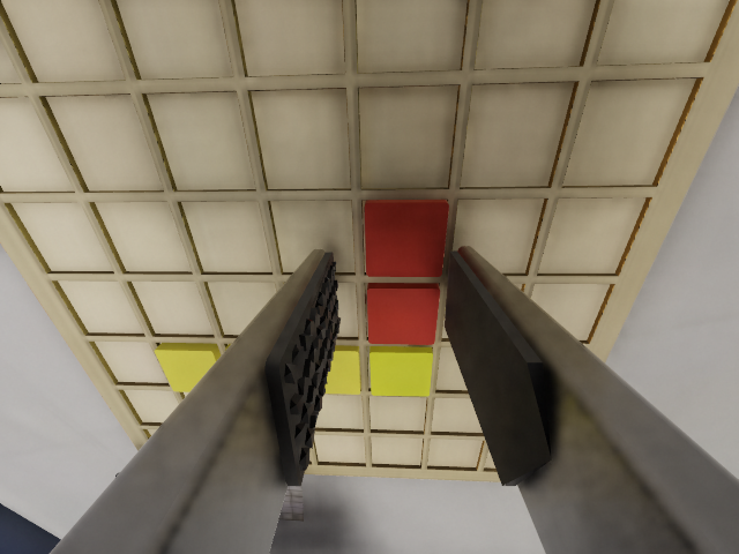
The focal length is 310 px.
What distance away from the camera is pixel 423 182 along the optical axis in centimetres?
9.3

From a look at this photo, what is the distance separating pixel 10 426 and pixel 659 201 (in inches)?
12.71

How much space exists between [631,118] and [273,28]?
0.10 metres

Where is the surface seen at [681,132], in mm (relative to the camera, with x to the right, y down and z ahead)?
(83, -39, 82)

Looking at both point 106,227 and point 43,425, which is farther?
point 43,425

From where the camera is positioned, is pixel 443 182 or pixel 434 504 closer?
pixel 443 182

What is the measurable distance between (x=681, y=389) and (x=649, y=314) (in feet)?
0.17

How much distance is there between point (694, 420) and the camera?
14.7cm

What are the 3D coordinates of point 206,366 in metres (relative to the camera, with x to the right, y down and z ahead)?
(-0.069, 0.038, 0.129)

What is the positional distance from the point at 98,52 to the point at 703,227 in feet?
0.62

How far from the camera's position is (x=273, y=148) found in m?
0.09

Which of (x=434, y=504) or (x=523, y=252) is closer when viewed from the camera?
(x=523, y=252)

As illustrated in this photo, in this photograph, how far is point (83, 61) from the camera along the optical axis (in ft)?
0.27

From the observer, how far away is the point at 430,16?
74 millimetres

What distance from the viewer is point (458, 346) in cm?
7.5

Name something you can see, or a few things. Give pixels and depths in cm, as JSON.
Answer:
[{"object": "red tile", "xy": [389, 237], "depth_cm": 9.6}, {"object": "yellow tile", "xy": [400, 364], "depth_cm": 12.3}]

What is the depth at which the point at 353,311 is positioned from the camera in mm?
118

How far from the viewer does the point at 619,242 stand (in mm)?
99
